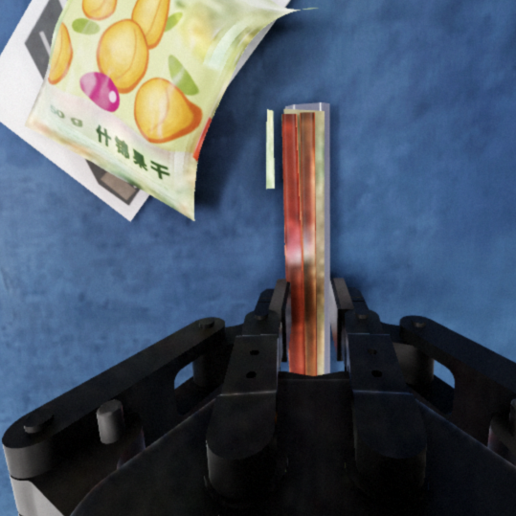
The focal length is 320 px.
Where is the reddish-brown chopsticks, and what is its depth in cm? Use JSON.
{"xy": [314, 213], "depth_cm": 14.4}
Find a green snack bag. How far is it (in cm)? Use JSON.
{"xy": [149, 94], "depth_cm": 12.1}
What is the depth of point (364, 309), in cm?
11.5
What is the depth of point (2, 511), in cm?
20.0
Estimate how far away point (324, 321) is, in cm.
15.8
